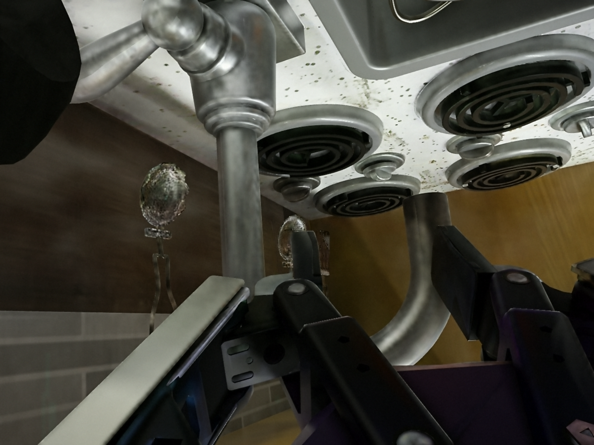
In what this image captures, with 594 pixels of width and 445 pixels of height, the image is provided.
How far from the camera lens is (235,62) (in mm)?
222

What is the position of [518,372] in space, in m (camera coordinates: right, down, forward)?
(0.041, 0.028, 0.091)

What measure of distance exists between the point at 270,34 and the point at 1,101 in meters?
0.203

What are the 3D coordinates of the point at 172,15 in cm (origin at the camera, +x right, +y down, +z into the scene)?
(-4.8, -8.1, 19.3)

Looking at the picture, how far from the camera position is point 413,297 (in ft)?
0.666

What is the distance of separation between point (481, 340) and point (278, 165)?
335mm

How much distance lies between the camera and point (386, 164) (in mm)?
505

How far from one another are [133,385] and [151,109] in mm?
305

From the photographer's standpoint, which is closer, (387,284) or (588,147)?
(588,147)

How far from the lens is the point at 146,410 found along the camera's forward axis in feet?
0.277

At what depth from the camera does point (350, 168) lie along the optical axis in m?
0.534

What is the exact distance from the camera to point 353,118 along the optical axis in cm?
39.1

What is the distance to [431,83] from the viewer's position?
0.366 metres

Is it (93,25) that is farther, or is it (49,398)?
(93,25)

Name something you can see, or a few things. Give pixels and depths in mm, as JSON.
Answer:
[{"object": "hob knob", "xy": [464, 149], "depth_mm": 484}, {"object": "tap lever", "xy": [196, 41], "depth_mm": 208}, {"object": "round utensil", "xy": [156, 190], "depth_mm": 309}]

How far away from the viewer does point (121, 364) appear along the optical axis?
3.58 inches

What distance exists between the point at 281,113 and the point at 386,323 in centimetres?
38.2

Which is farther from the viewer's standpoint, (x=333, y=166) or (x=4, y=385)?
(x=333, y=166)
